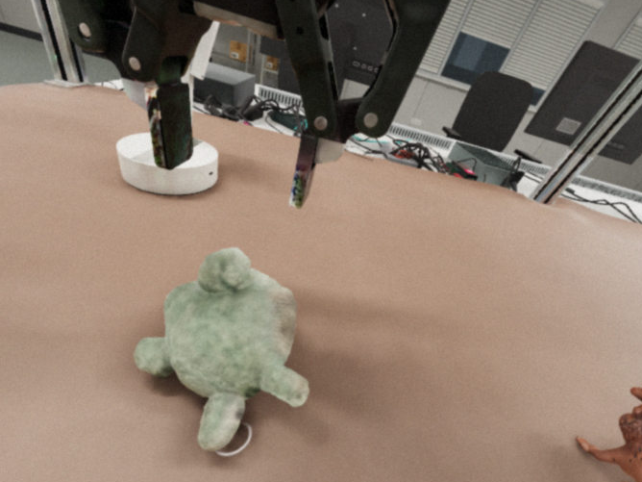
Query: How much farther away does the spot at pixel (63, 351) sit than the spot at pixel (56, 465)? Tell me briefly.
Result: Approximately 3.9 cm.
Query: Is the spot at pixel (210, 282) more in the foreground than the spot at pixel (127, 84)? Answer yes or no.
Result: no
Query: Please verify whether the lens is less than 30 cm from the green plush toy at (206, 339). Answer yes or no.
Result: yes
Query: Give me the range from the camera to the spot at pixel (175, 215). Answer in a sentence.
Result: That's 30.6 cm.
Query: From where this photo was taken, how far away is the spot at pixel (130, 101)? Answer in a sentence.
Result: I'd say 56.0 cm.
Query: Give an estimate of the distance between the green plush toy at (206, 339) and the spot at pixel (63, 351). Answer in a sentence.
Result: That's roughly 10.5 cm.
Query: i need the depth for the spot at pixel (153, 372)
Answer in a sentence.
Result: The spot at pixel (153, 372) sits about 15.8 cm away.
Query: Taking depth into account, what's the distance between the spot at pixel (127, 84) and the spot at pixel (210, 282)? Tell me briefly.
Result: Around 10.9 cm.
